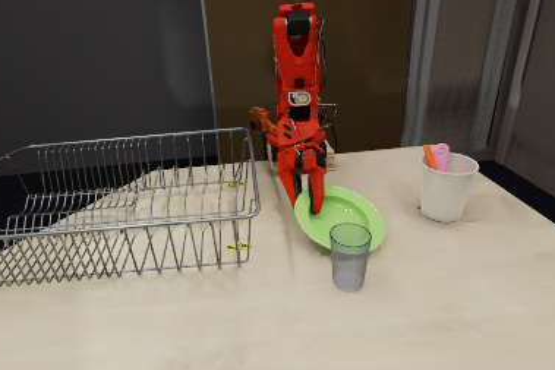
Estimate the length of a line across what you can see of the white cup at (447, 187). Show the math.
Real span ≈ 10.3 cm
Endpoints: (446, 222), (450, 152)
Span in pixels = √((450 − 446)² + (222 − 152)²) = 70 px
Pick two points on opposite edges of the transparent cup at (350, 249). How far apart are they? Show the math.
Real span ≈ 7.8 cm
Endpoints: (350, 223), (350, 292)
Span in pixels = 292 − 223 = 69 px
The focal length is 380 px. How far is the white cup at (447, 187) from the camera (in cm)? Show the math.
Distance from the camera = focal length × real span ÷ span in pixels = 380 × 10.3 ÷ 70 = 55.9 cm
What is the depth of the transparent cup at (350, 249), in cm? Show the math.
Distance from the camera = focal length × real span ÷ span in pixels = 380 × 7.8 ÷ 69 = 43.0 cm
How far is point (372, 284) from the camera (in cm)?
45.5
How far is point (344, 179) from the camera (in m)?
0.693
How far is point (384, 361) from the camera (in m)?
0.364
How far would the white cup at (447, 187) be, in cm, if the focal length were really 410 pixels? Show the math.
Distance from the camera = focal length × real span ÷ span in pixels = 410 × 10.3 ÷ 70 = 60.3 cm
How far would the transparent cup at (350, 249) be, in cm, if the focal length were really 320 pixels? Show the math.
Distance from the camera = focal length × real span ÷ span in pixels = 320 × 7.8 ÷ 69 = 36.2 cm
